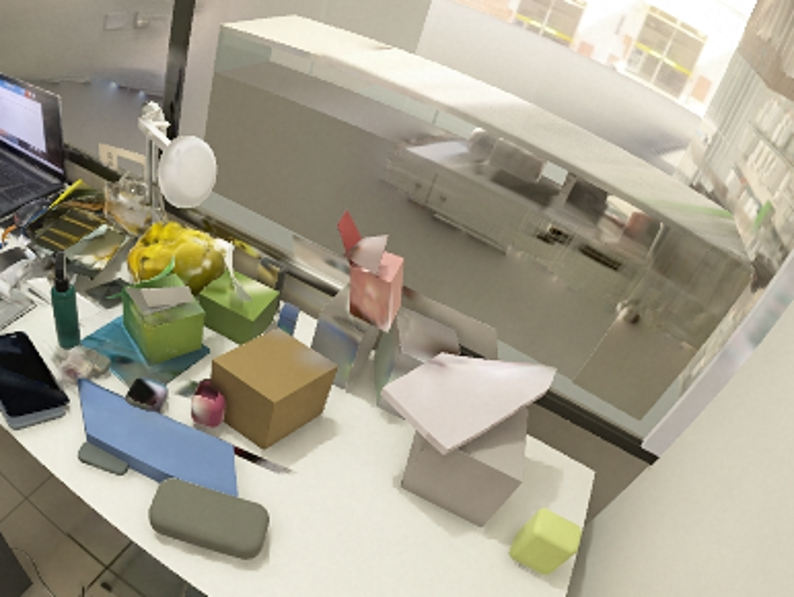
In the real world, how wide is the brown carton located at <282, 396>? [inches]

6.8 inches.

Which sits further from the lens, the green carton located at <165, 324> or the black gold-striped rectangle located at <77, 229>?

The black gold-striped rectangle.

